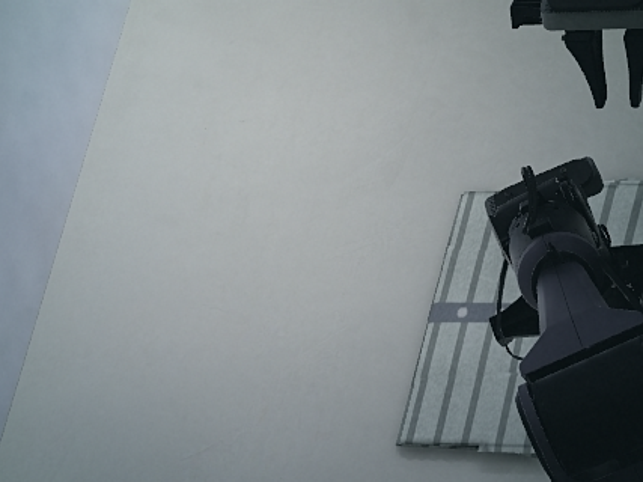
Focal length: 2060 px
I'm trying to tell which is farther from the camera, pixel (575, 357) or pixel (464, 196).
Pixel (464, 196).
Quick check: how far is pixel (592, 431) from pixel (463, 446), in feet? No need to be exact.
2 ft.
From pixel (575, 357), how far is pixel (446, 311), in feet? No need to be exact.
2 ft.
